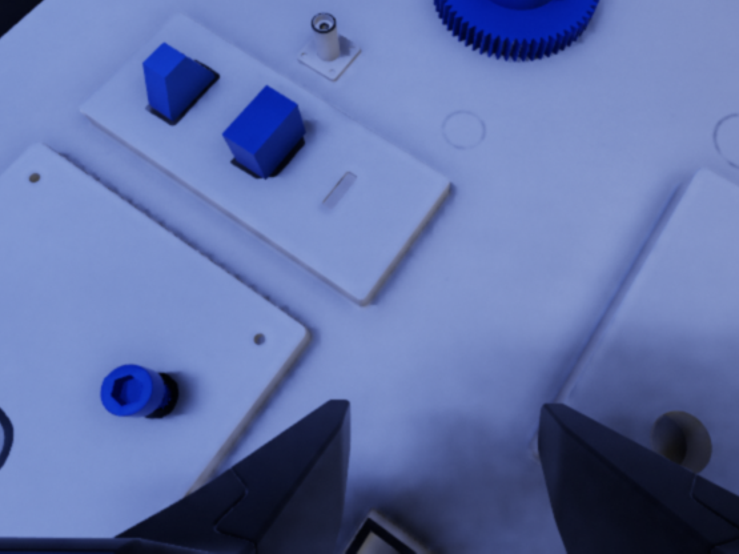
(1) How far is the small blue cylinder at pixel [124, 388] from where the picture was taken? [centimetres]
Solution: 14.1 centimetres
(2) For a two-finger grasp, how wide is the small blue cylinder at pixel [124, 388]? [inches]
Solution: 0.5 inches
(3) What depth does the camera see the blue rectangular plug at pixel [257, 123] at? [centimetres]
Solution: 16.3 centimetres
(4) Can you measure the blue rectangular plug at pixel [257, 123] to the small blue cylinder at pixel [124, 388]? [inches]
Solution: 3.2 inches
